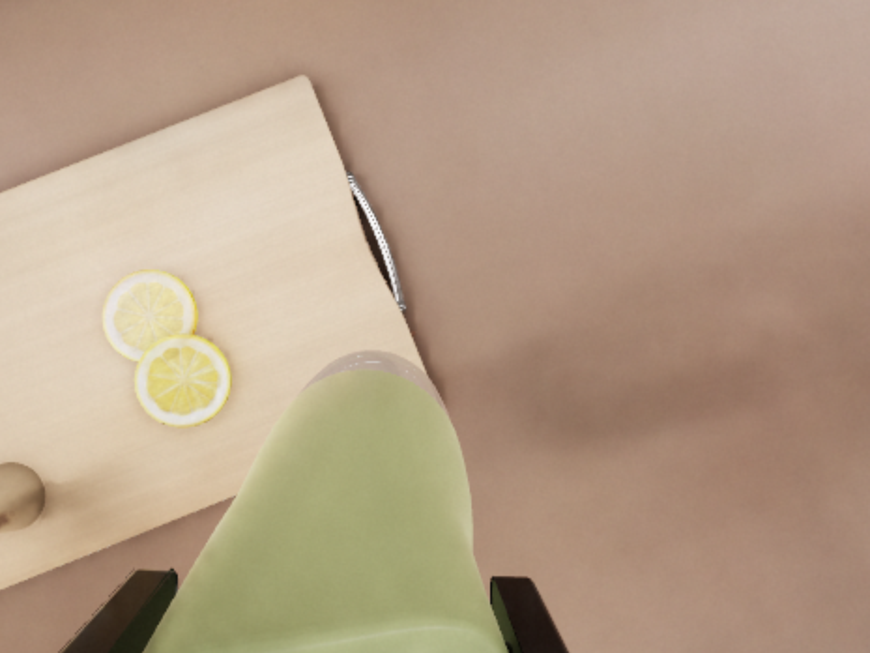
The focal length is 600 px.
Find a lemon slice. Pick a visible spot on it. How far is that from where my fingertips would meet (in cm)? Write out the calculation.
Where the fingertips would meet: at (343, 622), depth ≈ 11.3 cm
Lemon slice: at (165, 296), depth ≈ 38.6 cm
Forward = object depth - fingertip depth = 38.6 - 11.3 = 27.3 cm
Right of the fingertips ≈ -13.4 cm
Down from the fingertips ≈ -5.5 cm
Straight-line distance = √(forward² + right² + down²) = √(27.3² + (-13.4)² + (-5.5)²) = 30.9 cm
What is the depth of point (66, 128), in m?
0.404
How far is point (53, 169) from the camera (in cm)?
40.3
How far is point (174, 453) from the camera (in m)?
0.388
